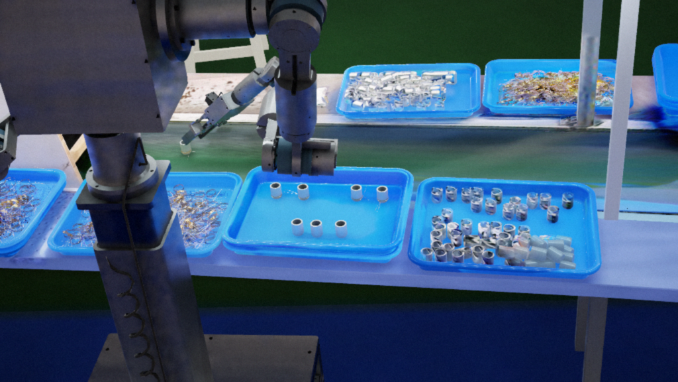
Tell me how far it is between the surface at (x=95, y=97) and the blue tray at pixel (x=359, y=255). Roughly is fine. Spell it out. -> Two feet.
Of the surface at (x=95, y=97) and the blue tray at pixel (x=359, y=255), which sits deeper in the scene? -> The blue tray at pixel (x=359, y=255).
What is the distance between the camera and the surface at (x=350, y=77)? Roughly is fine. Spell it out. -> Nine feet.
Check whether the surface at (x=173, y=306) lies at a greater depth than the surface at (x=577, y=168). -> No.
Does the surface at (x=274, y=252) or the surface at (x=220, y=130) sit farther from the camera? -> The surface at (x=220, y=130).
